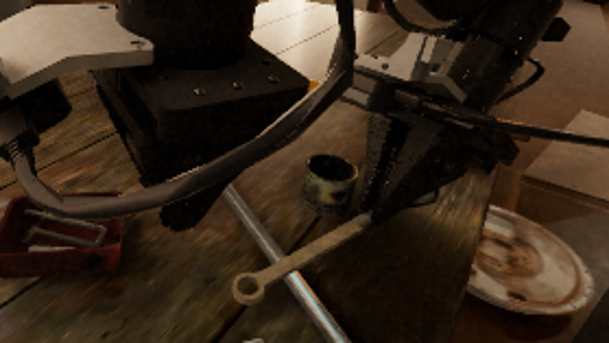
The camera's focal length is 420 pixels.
Of the wrench located at (287, 267) and the metal piston located at (337, 171), nearest the camera position is the wrench.
The distance from the camera to the point at (500, 261) comes out to 173.4 cm.
The image puts the point at (557, 29) at a depth of 35.1 cm.
The vector from the point at (500, 261) to the metal piston located at (337, 171) has a length of 140.3 cm.
The point at (51, 22) appears at a camera distance of 13.4 cm.
The point at (118, 71) is more remote from the camera than the point at (49, 64) by 3.3 cm.
Measured in 3D, the distance from the point at (51, 22) to the point at (551, 263) is 193.9 cm.
From where the picture was taken, the point at (551, 263) is about 181.3 cm away.
